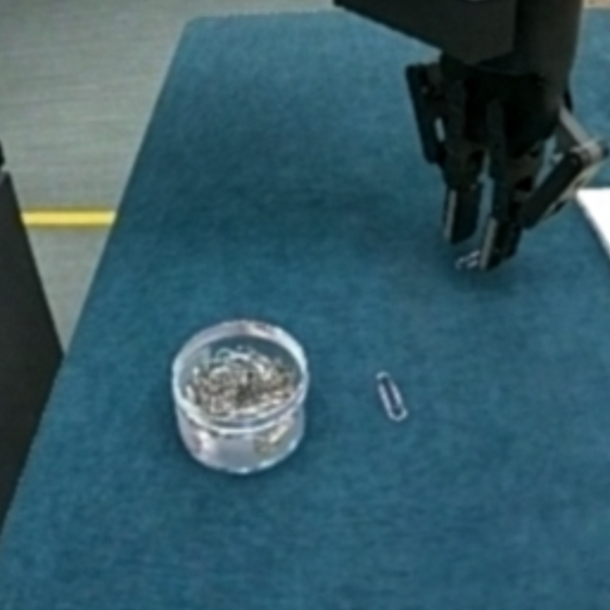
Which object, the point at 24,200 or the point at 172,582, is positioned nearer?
the point at 172,582

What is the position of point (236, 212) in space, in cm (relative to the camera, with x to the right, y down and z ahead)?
(-4.6, -6.2, 41.9)

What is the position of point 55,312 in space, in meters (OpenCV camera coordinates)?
(-0.570, 0.029, 1.387)

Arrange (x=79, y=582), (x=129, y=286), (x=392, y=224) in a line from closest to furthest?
(x=79, y=582)
(x=129, y=286)
(x=392, y=224)

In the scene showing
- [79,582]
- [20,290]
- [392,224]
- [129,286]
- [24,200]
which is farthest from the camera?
[24,200]

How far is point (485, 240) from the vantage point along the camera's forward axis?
351 mm

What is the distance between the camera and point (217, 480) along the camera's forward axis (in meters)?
0.27

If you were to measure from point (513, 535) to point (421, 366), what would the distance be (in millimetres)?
102

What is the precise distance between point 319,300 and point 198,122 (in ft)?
0.79

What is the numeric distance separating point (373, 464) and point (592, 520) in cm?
10.3

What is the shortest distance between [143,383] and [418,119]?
213mm

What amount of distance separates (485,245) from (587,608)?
0.20m

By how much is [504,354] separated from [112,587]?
0.22 metres

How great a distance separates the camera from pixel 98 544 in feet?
0.80

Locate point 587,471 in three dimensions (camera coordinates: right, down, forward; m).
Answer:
(0.132, 0.081, 0.272)

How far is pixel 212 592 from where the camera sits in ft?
0.77

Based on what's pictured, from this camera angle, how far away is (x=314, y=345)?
1.092 feet

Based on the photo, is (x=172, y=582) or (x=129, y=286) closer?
(x=172, y=582)

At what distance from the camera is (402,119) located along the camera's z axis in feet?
1.69

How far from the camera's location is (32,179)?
181.1 centimetres

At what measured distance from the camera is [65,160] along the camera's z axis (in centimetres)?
189.7

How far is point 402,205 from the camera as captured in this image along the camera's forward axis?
1.392 feet
